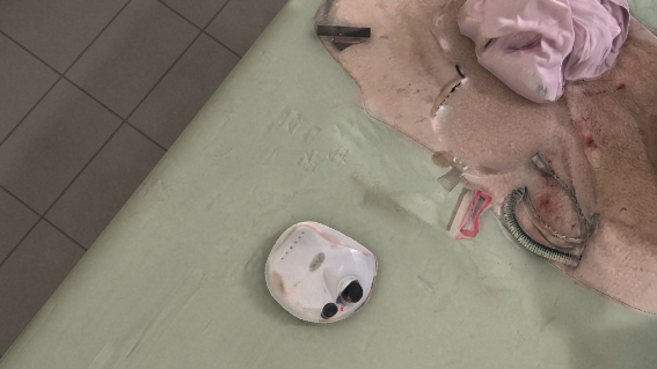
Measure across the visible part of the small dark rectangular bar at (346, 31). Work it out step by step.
Real span ≈ 8.0 cm
Edges: (317, 30), (370, 32)
Apparent span = √((370 − 317)² + (32 − 30)²) = 53 px
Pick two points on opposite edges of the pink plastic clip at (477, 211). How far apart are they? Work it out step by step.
Real span ≈ 6.9 cm
Edges: (468, 237), (484, 193)
Apparent span = √((484 − 468)² + (237 − 193)²) = 47 px
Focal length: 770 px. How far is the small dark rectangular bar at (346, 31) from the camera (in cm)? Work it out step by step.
Distance from the camera = focal length × real span ÷ apparent span = 770 × 8.0 ÷ 53 = 116.2 cm
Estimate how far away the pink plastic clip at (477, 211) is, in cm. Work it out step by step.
Distance from the camera = focal length × real span ÷ apparent span = 770 × 6.9 ÷ 47 = 113.0 cm
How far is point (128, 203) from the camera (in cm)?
112.6
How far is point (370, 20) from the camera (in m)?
1.184
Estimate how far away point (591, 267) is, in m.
1.112
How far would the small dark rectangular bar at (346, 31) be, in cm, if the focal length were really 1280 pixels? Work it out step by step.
Distance from the camera = focal length × real span ÷ apparent span = 1280 × 8.0 ÷ 53 = 193.2 cm
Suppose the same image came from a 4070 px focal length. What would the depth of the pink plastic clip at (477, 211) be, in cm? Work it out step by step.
Distance from the camera = focal length × real span ÷ apparent span = 4070 × 6.9 ÷ 47 = 597.5 cm
